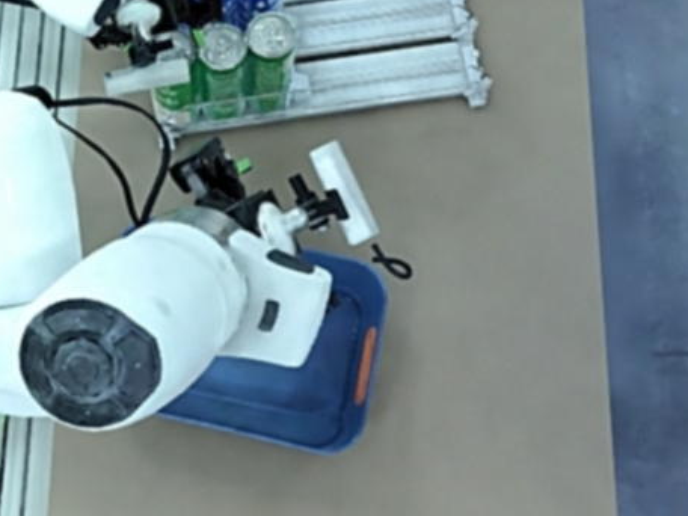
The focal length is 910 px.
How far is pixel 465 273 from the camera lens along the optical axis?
1055mm

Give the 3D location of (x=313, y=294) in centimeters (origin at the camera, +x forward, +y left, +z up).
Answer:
(55.8, 2.0, -2.3)

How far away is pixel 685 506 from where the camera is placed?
191.3 cm

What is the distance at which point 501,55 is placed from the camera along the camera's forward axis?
1.137 m

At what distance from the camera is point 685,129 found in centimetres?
214.6

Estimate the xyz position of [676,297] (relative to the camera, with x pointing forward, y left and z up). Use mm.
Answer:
(2034, -683, -88)

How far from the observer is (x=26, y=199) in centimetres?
46.3

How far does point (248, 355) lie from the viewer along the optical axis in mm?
568

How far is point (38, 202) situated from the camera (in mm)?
469

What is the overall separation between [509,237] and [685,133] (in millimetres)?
1228

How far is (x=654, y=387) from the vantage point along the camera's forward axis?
6.475 feet

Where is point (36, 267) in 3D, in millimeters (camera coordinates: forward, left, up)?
(474, 167, -5)

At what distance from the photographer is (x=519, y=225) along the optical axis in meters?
1.079
